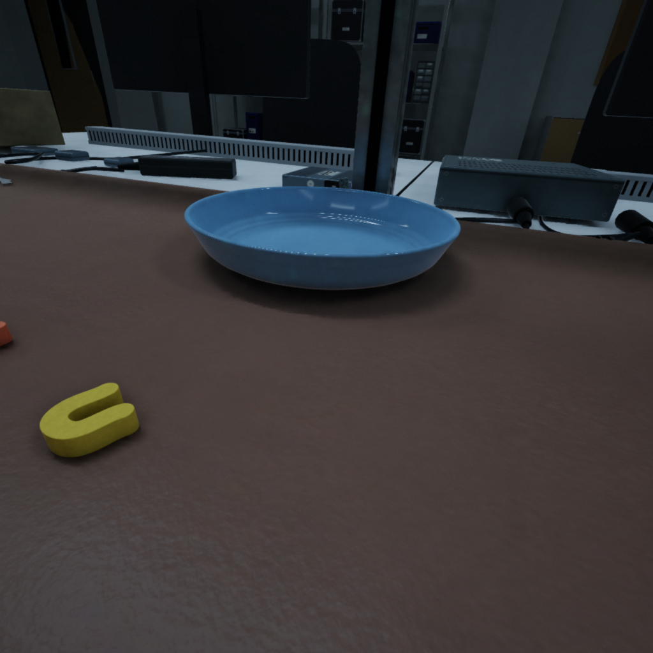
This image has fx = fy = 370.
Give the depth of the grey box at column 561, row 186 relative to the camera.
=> 17.9 inches
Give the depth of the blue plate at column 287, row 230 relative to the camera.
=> 13.0 inches
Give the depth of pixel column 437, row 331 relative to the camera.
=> 7.7 inches
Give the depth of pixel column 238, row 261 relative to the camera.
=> 8.5 inches
